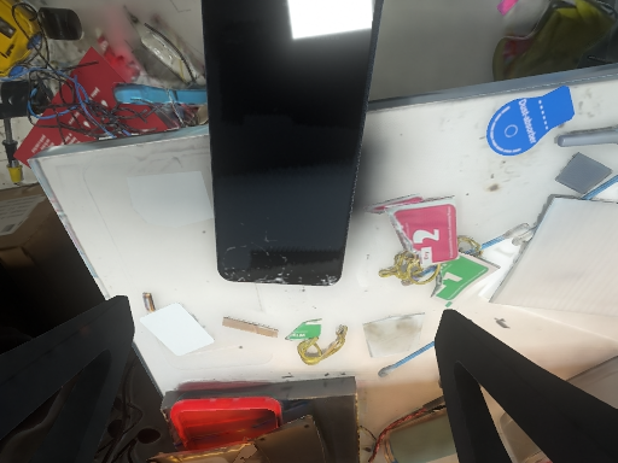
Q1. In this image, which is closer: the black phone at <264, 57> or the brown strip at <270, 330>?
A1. The black phone sits closer.

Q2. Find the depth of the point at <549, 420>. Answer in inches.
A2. I'd estimate 2.7 in.

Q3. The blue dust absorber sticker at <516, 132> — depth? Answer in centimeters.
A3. 20.2 cm from the camera.

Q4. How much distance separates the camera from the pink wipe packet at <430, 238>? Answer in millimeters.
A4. Depth: 229 mm.

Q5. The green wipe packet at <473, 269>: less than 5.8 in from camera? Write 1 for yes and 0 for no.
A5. 0

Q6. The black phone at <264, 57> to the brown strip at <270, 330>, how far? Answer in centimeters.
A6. roughly 17.9 cm

